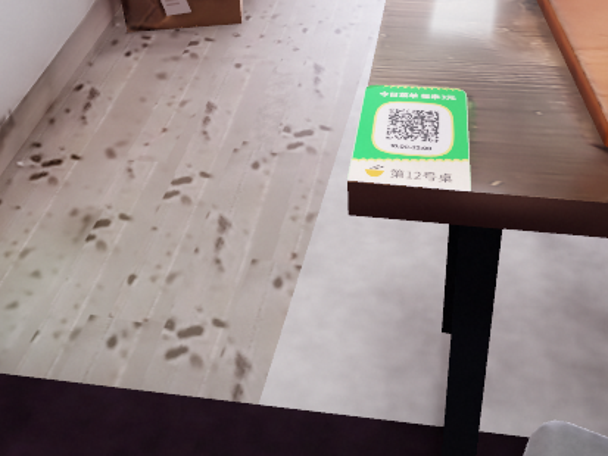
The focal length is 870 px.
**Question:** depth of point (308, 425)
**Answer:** 1.345 meters.

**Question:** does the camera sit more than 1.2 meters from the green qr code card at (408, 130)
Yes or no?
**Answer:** No.

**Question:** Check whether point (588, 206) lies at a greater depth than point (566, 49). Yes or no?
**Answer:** No.

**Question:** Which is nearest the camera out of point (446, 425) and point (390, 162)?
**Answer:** Point (390, 162).

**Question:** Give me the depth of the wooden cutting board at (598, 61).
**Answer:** 0.680 meters.

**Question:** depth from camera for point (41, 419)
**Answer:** 1.372 meters.

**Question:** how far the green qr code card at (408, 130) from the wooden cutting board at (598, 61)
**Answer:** 0.168 meters.

